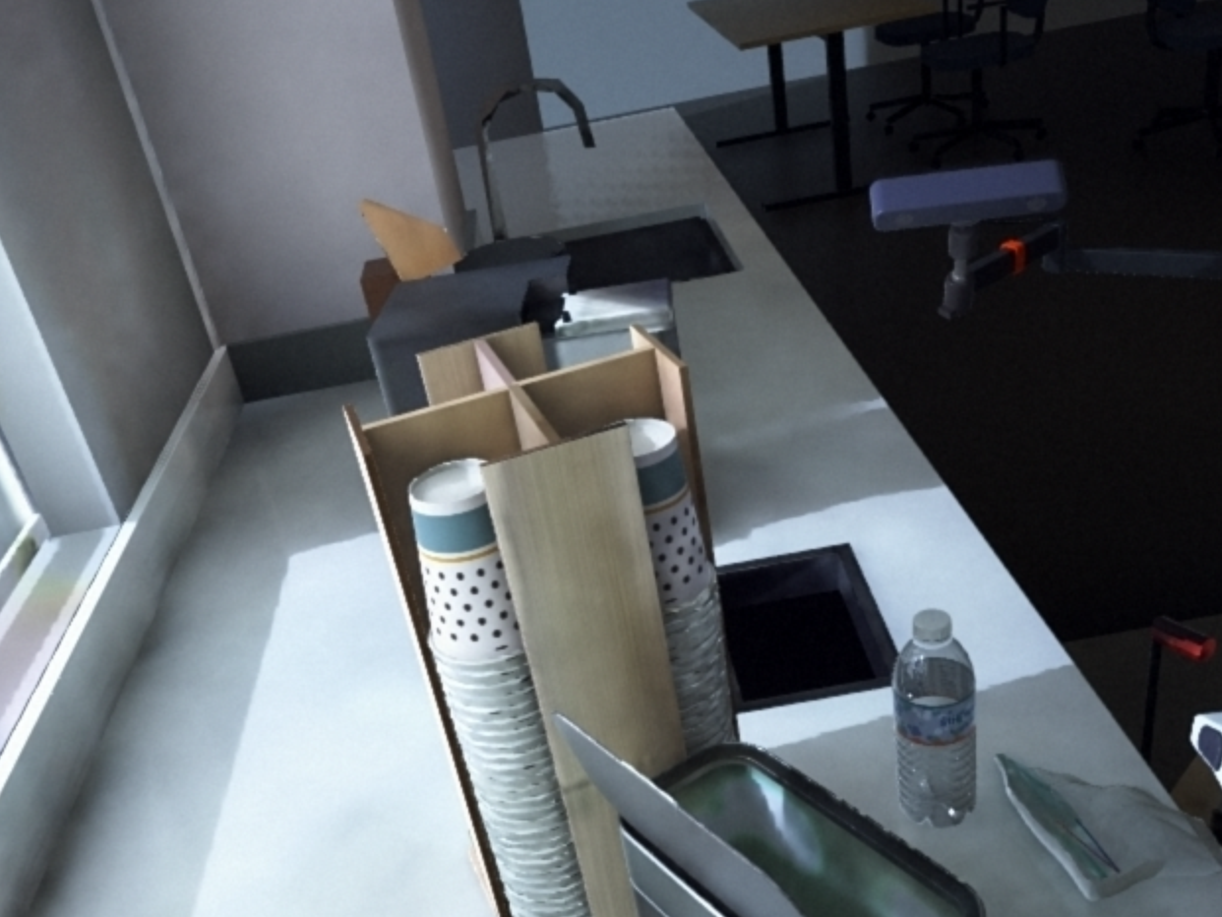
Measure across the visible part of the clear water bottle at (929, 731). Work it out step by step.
Actual span: about 6.4 cm
Opposite edges: (895, 731), (976, 731)
Apparent span = 976 - 895 = 81 px
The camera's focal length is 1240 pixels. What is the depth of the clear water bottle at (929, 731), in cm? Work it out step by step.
Depth = focal length * actual span / apparent span = 1240 * 6.4 / 81 = 98.0 cm
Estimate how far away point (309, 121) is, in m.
2.000
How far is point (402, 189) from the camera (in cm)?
206.7
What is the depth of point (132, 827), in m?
1.249
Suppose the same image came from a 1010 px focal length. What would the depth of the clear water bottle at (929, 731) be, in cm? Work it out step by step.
Depth = focal length * actual span / apparent span = 1010 * 6.4 / 81 = 79.8 cm
